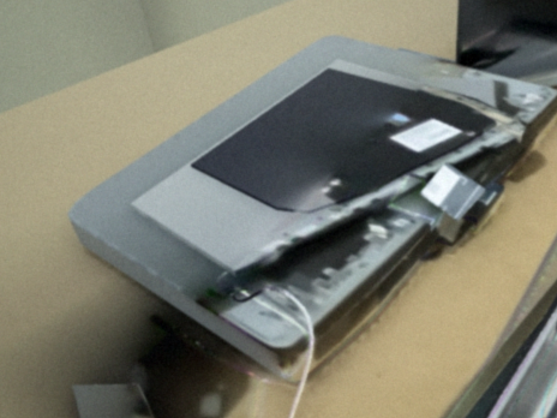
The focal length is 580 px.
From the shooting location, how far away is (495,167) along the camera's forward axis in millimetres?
338

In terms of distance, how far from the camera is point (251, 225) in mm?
307

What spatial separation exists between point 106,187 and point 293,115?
0.421 ft

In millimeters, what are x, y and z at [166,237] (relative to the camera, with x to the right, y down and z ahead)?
(-59, 15, 314)

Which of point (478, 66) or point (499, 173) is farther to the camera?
point (478, 66)

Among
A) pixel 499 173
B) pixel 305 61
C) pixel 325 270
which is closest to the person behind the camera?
pixel 325 270

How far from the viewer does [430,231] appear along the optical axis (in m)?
0.29

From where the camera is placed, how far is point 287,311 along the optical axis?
0.26m

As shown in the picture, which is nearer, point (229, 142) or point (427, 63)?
point (229, 142)

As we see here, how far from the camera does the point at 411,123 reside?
0.36 metres

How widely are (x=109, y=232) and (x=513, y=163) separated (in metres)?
0.24

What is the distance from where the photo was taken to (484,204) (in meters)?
0.32

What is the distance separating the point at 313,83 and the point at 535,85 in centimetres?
16.0

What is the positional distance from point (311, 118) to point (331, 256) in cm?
13.4

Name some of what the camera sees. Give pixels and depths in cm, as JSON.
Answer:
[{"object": "grey rectangular slab", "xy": [319, 174], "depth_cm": 33.2}]

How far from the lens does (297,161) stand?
13.64 inches

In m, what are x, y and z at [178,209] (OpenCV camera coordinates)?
(-0.055, 0.000, 0.327)

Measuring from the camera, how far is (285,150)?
0.36m
